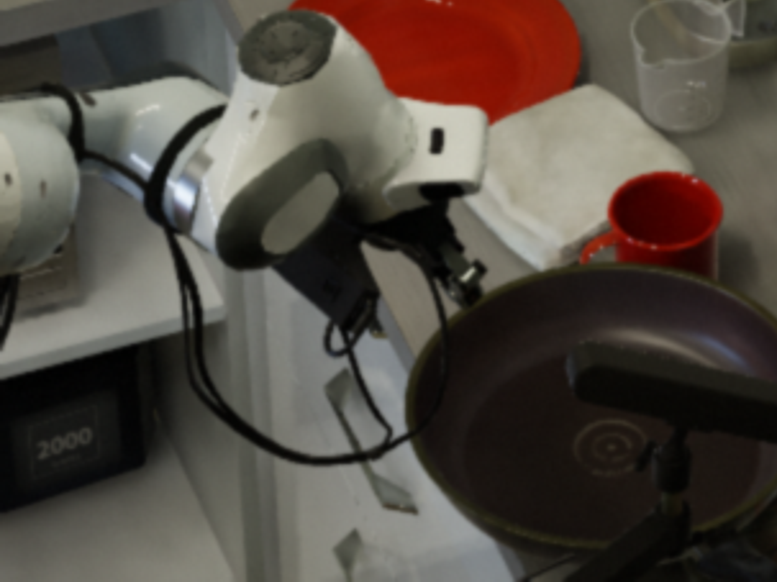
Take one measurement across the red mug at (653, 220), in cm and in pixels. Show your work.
Actual span ≈ 8.8 cm
Opposite edges: (607, 215), (717, 228)
Span in pixels = √((717 - 607)² + (228 - 215)²) = 111 px
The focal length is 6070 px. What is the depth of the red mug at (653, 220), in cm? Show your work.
Distance = focal length · actual span / span in pixels = 6070 · 8.8 / 111 = 481.2 cm
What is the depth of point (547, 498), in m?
4.637
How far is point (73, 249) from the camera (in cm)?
536.4
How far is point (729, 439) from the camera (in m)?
4.689
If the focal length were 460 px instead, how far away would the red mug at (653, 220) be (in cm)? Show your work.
Distance = focal length · actual span / span in pixels = 460 · 8.8 / 111 = 36.5 cm
